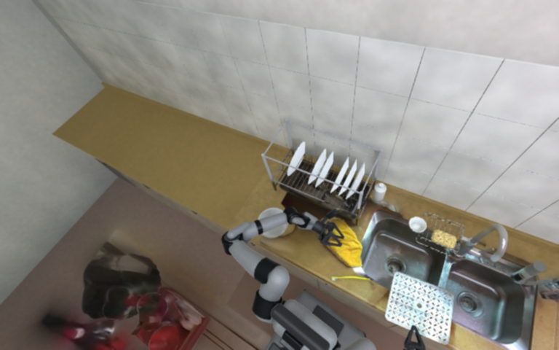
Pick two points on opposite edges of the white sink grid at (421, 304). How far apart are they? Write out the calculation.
Real size ≈ 18.9 cm
Edge pixels: (414, 325), (430, 283)
Apparent size = √((430 - 414)² + (325 - 283)²) = 45 px
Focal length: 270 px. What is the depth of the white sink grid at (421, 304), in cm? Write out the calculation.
Distance from the camera = focal length · real size / apparent size = 270 · 18.9 / 45 = 113.4 cm
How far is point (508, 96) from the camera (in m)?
0.796
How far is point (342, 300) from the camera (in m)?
1.788
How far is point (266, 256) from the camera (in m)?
1.907
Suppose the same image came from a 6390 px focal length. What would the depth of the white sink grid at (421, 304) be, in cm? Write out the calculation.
Distance from the camera = focal length · real size / apparent size = 6390 · 18.9 / 45 = 2683.8 cm
